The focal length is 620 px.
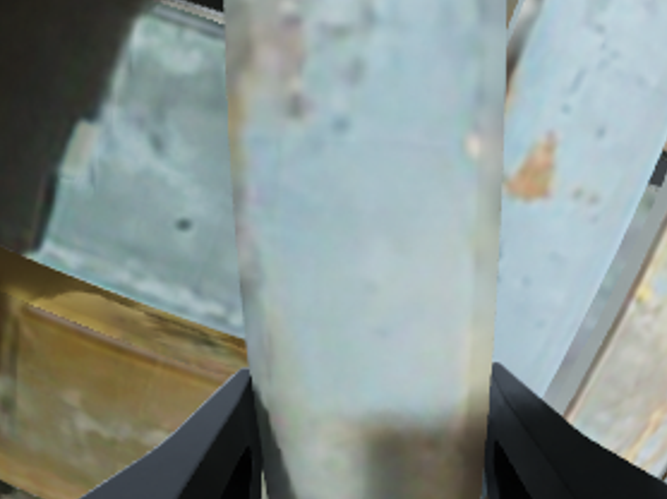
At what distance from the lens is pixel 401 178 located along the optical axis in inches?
3.70

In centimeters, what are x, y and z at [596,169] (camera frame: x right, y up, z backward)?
(5.6, 1.7, -12.4)

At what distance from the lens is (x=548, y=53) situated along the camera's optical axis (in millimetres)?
116

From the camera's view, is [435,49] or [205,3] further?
[205,3]

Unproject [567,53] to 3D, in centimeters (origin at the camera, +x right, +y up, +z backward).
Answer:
(4.7, 4.0, -11.6)

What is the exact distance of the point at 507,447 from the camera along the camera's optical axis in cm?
9.2

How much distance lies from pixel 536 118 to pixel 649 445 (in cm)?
9.6

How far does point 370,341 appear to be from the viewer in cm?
10.4

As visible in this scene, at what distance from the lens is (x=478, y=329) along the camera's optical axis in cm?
10.1

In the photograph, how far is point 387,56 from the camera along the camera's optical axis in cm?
8.8

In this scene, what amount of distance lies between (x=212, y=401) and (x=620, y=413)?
0.106 m

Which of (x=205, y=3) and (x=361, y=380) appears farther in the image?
(x=205, y=3)

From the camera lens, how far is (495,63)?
0.285ft

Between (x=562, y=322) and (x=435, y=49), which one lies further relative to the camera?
(x=562, y=322)

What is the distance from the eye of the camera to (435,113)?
0.296 feet

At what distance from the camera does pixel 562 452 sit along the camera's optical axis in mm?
73

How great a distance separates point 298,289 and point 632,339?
0.087 metres

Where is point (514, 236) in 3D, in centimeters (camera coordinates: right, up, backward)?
(3.9, 0.3, -12.9)

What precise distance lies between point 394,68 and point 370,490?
0.078 meters

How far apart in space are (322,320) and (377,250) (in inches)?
0.61

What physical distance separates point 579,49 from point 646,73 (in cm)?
1.7
